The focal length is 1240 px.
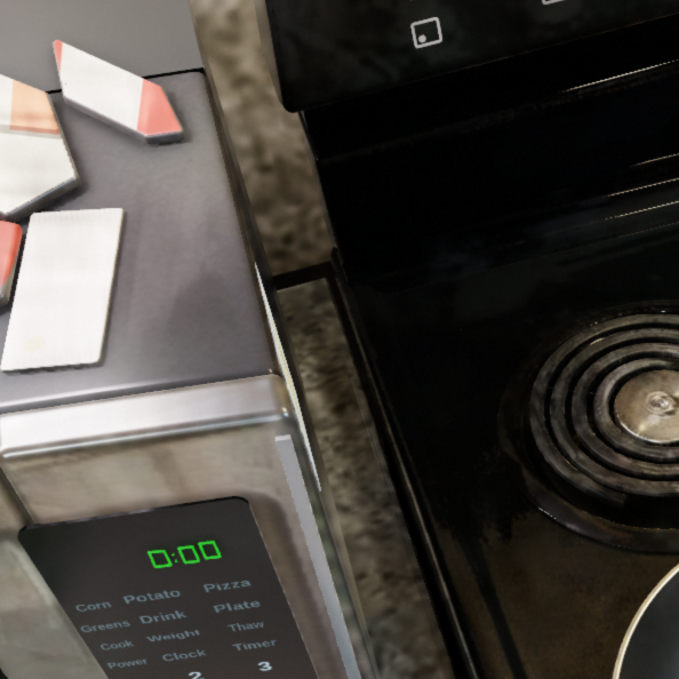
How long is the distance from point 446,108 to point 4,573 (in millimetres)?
427

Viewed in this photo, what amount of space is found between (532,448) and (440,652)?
124mm

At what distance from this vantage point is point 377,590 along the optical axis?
69.7 centimetres

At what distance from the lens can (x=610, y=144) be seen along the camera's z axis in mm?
790

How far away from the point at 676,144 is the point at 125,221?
1.412 feet

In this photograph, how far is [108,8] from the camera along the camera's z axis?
0.619 meters

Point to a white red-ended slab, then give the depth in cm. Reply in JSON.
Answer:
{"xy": [111, 88], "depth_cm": 56.1}

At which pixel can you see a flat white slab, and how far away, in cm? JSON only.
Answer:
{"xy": [58, 260], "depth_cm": 48.5}

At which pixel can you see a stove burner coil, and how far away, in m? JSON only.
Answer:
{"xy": [646, 406], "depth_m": 0.669}

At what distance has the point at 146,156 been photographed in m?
0.529

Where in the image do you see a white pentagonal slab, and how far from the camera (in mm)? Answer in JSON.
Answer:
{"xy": [15, 161], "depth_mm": 531}

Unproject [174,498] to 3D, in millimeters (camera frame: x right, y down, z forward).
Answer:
(-57, 55, 434)

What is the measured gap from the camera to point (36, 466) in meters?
0.420

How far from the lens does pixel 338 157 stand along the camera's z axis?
760 mm

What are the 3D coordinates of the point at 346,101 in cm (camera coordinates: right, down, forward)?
(0.6, -14.1, 76.8)

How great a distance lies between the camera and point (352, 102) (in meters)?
0.770

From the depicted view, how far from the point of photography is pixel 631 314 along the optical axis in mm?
736
